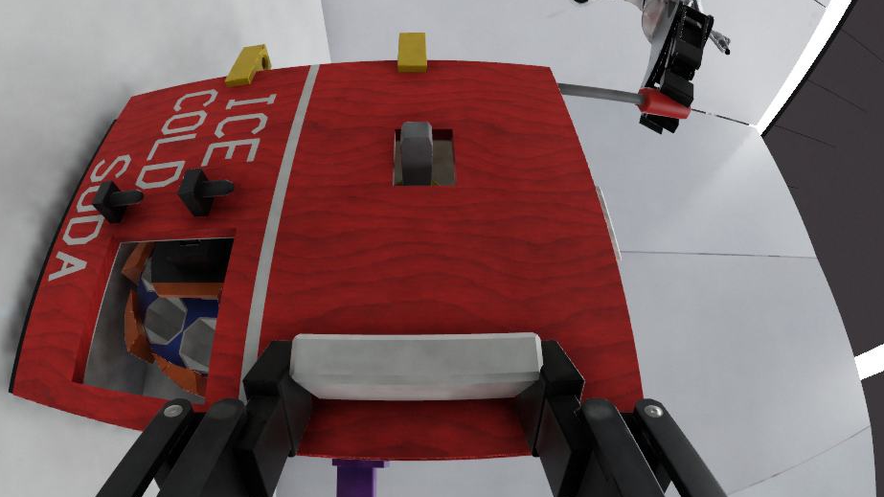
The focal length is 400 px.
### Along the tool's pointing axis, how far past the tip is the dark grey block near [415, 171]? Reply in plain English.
Estimated 6.1 cm.

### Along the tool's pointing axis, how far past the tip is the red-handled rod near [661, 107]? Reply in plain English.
Estimated 11.8 cm.

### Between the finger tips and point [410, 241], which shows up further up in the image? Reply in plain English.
In the image, point [410, 241] appears further up.

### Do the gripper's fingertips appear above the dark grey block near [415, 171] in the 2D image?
No.

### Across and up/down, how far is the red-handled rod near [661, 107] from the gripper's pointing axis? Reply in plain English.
You'd move 13.1 cm to the right and 8.2 cm up.

